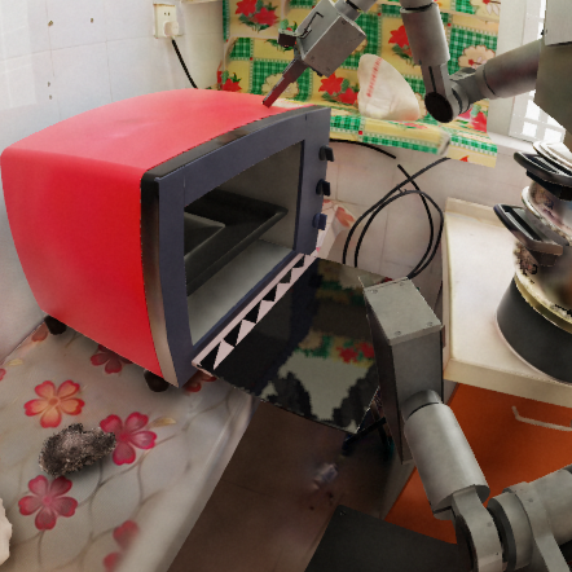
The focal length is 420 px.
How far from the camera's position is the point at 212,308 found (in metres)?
0.611

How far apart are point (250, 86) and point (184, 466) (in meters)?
1.101

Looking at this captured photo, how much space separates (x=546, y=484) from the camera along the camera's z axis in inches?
8.49

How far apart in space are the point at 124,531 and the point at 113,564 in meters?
0.043

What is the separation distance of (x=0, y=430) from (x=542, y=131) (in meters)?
1.388

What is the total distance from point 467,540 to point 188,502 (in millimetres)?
326

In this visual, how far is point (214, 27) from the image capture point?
41.89 inches

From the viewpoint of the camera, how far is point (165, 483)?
1.452ft

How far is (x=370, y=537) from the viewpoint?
76.1 centimetres

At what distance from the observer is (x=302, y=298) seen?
649 mm

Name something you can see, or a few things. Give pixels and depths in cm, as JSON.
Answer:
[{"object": "off-white bag", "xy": [379, 95], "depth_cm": 91.6}, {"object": "steel wool scourer", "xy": [75, 449], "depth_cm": 42.0}, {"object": "steamer pot", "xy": [559, 269], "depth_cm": 50.6}, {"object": "black power cord", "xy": [414, 271], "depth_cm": 109.7}, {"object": "red oven", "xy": [88, 206], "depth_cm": 41.9}]

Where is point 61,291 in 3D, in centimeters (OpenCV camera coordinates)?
(-31.4, 0.6, 53.4)

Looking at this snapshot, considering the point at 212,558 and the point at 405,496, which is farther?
the point at 212,558

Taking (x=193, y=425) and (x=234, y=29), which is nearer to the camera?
(x=193, y=425)

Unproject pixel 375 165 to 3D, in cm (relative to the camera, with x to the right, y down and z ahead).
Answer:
(24.3, -32.3, 108.6)

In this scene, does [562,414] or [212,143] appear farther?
[562,414]

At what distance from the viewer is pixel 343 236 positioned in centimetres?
122.9

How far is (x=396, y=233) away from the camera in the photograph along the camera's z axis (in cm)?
117.1
